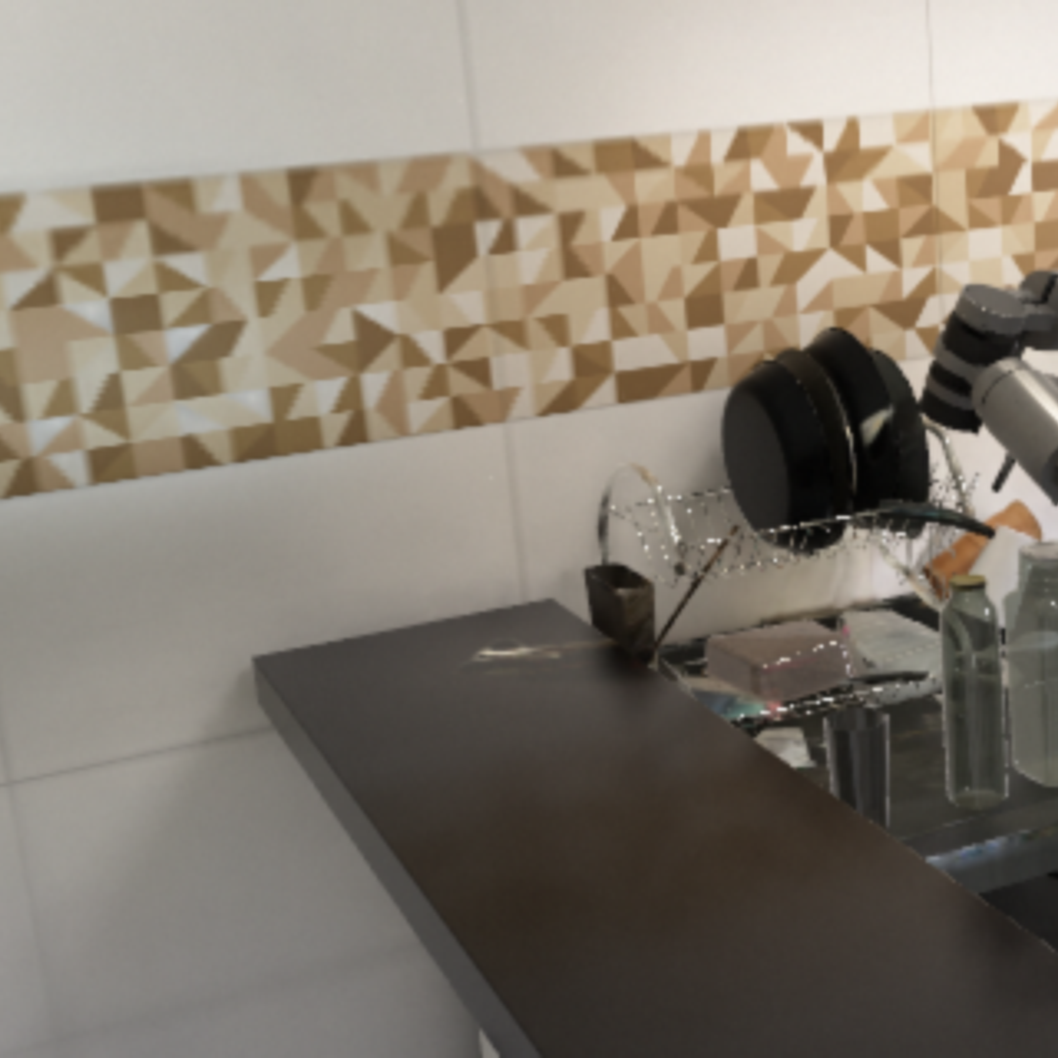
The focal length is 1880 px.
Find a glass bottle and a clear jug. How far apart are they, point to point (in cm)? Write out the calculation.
Glass bottle: at (976, 748), depth ≈ 211.8 cm
Clear jug: at (1049, 748), depth ≈ 216.9 cm
Difference across the image ≈ 8.9 cm
Depth difference = 216.9 − 211.8 = 5.1 cm
Total distance = √(difference across the image² + depth difference²) = √(8.9² + 5.1²) = 10.3 cm
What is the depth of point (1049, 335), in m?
2.013
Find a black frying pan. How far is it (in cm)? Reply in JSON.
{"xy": [861, 401], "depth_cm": 227.4}
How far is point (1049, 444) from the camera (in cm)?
183.8
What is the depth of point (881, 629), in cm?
243.5
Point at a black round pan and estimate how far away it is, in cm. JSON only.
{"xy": [795, 464], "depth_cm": 225.2}
